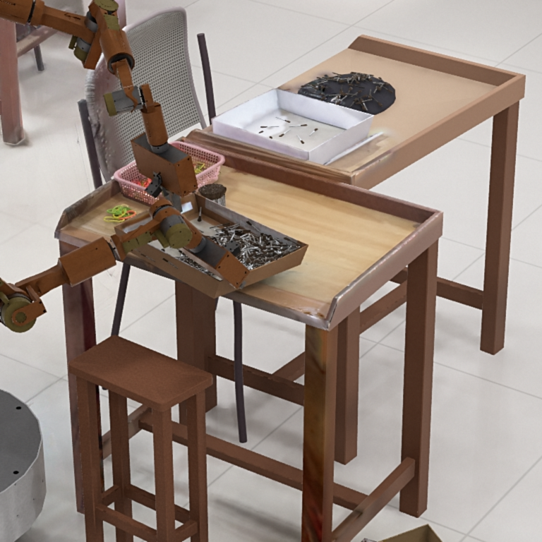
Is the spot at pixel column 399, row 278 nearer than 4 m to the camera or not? no
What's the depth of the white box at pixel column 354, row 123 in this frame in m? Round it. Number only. 4.7
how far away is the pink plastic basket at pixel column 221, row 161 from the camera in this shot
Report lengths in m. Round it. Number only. 4.5
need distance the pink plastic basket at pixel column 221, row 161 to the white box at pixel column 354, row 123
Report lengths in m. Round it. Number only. 0.4
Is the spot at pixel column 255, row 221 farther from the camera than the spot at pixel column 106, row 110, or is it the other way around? spot at pixel column 106, row 110
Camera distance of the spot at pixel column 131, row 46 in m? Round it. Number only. 4.9
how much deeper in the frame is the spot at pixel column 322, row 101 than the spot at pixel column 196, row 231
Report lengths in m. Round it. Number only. 0.9
